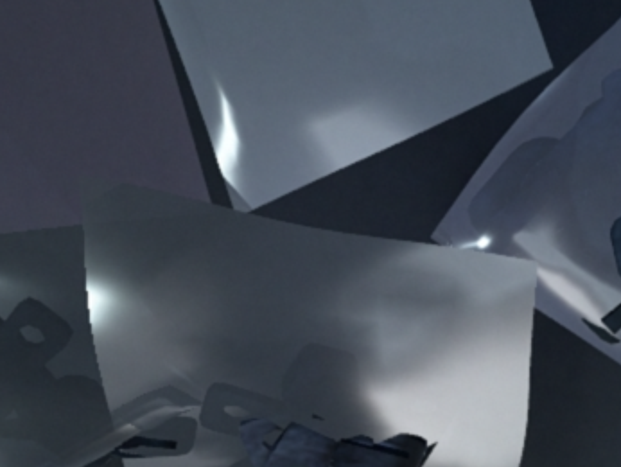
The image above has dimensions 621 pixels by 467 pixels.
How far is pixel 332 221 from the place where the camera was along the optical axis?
110 mm

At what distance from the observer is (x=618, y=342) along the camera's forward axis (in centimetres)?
11.3

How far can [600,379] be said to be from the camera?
0.12 metres

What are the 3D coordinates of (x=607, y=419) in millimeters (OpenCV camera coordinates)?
(41, 25, 121)

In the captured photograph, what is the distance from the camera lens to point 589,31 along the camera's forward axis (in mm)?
98

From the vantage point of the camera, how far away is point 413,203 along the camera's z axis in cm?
10.8

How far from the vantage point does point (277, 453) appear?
0.12 m

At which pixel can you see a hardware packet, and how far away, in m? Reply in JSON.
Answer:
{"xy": [289, 347], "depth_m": 0.104}

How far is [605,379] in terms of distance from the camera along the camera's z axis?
0.387ft

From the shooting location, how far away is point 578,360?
117 mm

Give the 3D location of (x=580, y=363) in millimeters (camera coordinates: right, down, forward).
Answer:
(36, 17, 117)
